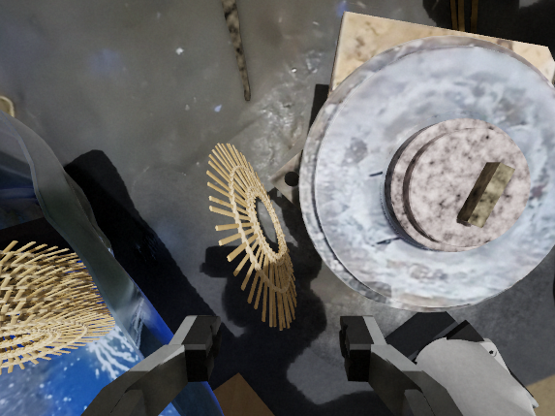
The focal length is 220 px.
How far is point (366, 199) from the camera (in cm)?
17.5
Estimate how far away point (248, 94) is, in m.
0.412
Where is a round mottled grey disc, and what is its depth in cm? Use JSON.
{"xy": [444, 162], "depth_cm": 14.8}
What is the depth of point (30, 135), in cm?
26.7
